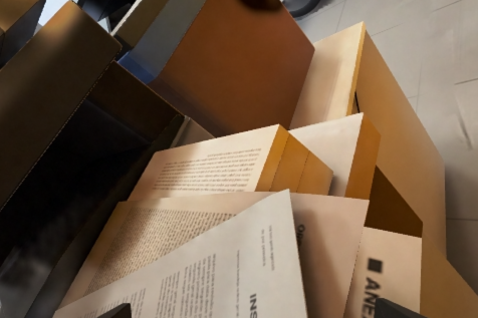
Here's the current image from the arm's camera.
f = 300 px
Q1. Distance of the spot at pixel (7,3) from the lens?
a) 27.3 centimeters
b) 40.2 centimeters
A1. a

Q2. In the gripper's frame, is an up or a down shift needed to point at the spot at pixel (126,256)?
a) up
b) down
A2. b

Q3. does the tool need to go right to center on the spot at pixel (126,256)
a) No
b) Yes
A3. a

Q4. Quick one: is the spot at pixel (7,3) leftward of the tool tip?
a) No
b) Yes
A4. b

